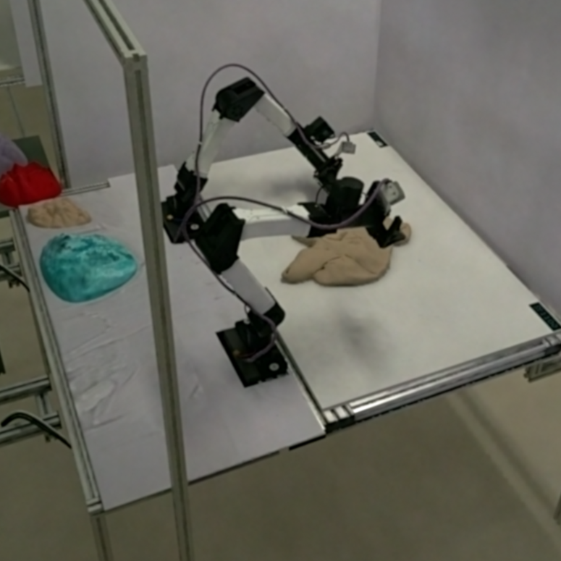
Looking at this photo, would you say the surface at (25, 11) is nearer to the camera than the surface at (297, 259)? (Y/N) N
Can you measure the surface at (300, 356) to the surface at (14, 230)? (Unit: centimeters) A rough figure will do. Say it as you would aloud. Ninety-nine centimetres
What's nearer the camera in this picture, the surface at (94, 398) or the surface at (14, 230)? The surface at (94, 398)
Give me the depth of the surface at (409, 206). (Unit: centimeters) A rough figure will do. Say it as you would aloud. Two hundred sixty centimetres
